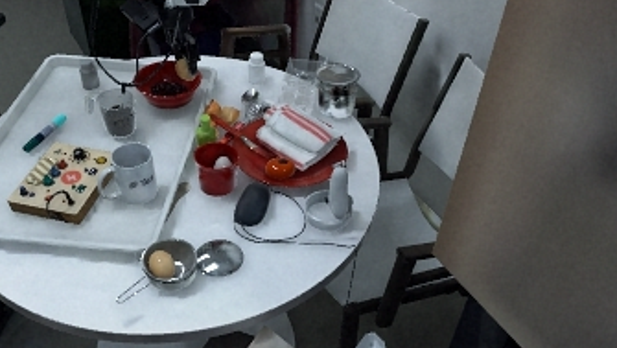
Input: Checking: how far is the clear jug at [126, 100] from my camera right now? A rough figure will do.
Output: 1.4 metres.
Input: In this picture, how far from the camera is the steel colander at [175, 247]? A rough figure will do.
Output: 1.1 metres.
Input: Along the viewing direction, how far away is the white chair at [384, 59]? A rough figure will do.
Output: 2.0 metres.
Input: The red mug at [209, 185] — depth? A rough figure will do.
Output: 1.3 metres.
Input: Please determine whether the surface at [15, 337] is closer to the camera than the surface at [8, 238]. Yes or no?
Output: No.
